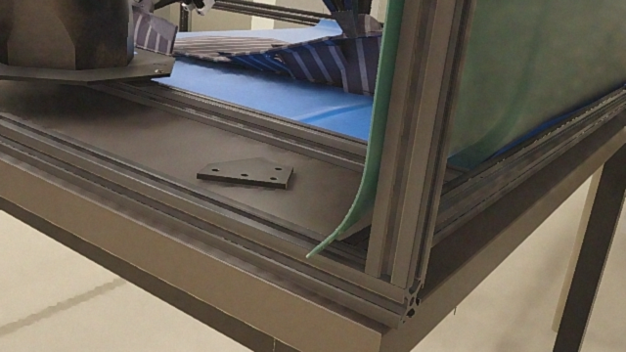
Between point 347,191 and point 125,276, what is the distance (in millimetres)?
174

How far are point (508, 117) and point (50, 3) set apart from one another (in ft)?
1.19

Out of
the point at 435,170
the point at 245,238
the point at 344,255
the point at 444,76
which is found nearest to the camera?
the point at 444,76

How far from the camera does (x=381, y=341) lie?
25.4 cm

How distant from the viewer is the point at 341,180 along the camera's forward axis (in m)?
0.43

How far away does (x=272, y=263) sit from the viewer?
0.29m

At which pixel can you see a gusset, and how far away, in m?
(258, 168), 0.417 m

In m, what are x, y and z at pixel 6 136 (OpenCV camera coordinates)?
(-0.201, -0.026, 0.398)

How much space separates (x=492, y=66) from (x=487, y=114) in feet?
0.12

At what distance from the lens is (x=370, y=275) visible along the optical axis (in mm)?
256

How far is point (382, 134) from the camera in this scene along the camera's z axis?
238 mm

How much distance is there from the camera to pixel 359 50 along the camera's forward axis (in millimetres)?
686

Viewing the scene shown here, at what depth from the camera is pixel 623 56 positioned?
69.3 cm

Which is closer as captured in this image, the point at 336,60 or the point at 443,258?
the point at 443,258

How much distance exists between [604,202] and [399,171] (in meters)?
1.13

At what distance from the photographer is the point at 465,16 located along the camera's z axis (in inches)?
8.73

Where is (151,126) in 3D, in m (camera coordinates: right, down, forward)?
(-0.134, -0.041, 0.505)

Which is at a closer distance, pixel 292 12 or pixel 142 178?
pixel 142 178
